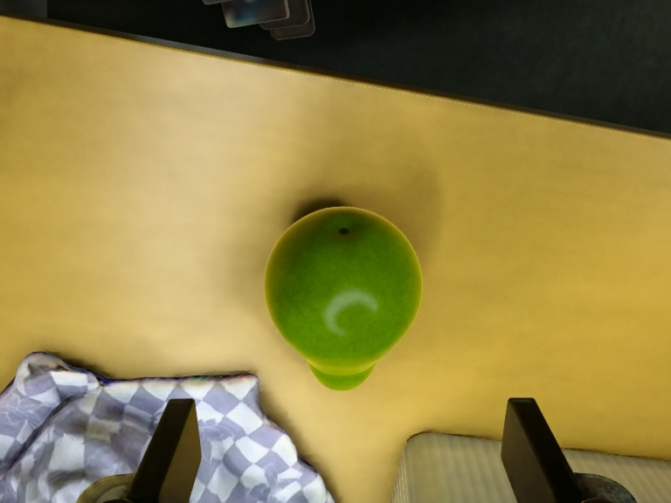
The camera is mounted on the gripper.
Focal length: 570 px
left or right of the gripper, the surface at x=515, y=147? right
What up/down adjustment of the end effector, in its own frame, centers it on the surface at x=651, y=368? down 6.6 centimeters
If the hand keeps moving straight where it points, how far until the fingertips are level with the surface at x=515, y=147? 11.1 centimeters
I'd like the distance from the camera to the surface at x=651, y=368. 30.1 centimeters
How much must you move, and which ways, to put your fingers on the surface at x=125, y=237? left 10.5 centimeters / up 0.9 centimeters / forward 11.1 centimeters
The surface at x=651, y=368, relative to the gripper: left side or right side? right
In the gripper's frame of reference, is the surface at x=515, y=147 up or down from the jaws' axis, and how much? up 5.3 centimeters
